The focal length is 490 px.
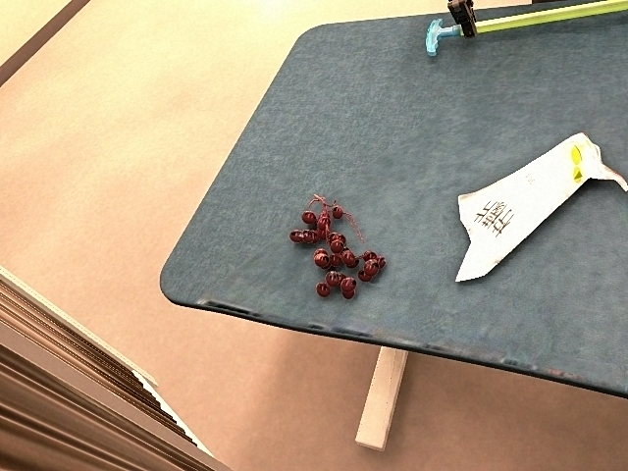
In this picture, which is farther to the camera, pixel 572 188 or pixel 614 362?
pixel 572 188

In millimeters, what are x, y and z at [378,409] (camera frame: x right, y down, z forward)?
(162, 440, 1231)

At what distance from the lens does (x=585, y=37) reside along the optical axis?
32.32 inches

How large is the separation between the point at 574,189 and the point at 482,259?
5.81 inches

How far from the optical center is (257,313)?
2.191 ft

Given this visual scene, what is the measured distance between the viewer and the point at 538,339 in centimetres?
53.8

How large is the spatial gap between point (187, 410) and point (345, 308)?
38.52 inches

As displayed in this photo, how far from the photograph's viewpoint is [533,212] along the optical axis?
2.000ft

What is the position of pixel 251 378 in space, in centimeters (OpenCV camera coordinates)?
(-18.2, 41.7, 142.4)

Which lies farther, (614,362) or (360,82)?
(360,82)

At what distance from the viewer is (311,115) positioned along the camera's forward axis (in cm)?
90.9

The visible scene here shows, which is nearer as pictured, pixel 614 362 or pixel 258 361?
pixel 614 362

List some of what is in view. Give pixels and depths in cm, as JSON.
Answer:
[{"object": "white snack bag", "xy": [504, 212], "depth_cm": 62.3}]

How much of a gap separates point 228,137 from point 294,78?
125.2 centimetres

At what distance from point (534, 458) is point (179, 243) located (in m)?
0.916

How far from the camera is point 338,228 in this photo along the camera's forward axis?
720mm

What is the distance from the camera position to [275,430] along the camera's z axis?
130.8 cm

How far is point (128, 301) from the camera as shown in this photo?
1.755 meters
